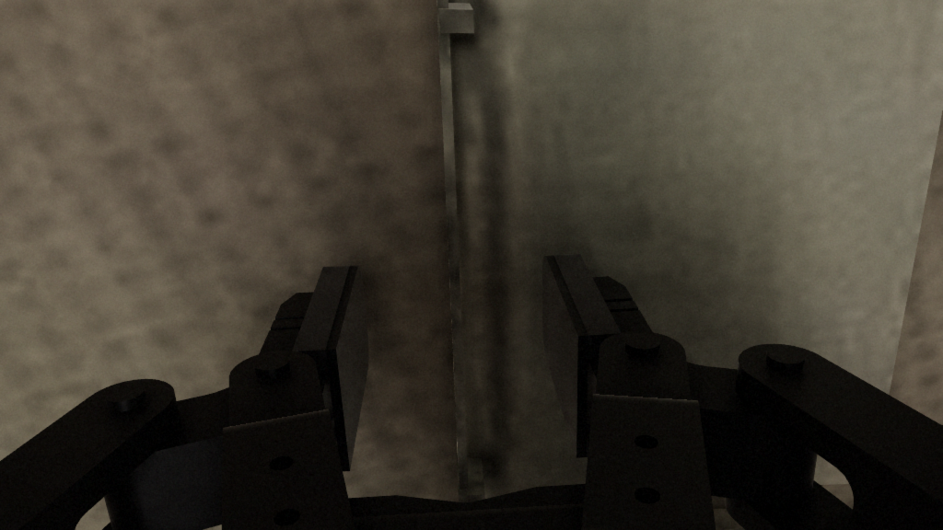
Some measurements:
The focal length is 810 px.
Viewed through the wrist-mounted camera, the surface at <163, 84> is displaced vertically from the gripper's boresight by 40 millimeters up.
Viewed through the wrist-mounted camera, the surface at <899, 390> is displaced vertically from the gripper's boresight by 34 millimeters down.
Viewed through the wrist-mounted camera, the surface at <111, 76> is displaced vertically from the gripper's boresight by 42 millimeters up.
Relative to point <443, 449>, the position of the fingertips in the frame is higher.
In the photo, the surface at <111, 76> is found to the left of the gripper.
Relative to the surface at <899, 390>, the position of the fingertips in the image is higher.
